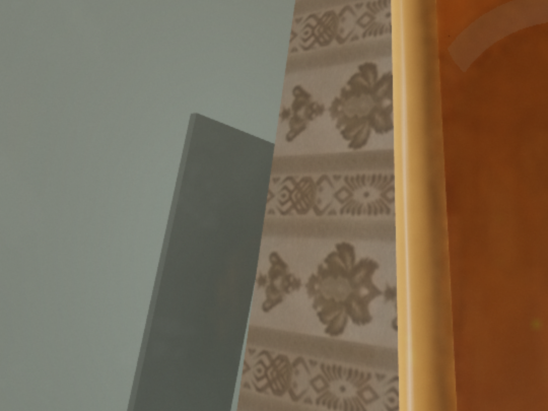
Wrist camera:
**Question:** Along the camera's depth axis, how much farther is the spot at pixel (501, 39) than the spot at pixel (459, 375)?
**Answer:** 3 centimetres.

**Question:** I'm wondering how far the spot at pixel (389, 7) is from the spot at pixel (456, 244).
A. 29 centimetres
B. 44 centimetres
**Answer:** B.

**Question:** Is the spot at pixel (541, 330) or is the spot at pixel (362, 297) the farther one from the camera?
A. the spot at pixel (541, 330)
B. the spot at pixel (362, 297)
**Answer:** B.

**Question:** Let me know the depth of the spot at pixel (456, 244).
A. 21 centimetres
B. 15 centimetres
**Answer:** B.

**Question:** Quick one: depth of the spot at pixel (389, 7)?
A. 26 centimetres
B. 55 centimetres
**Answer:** B.

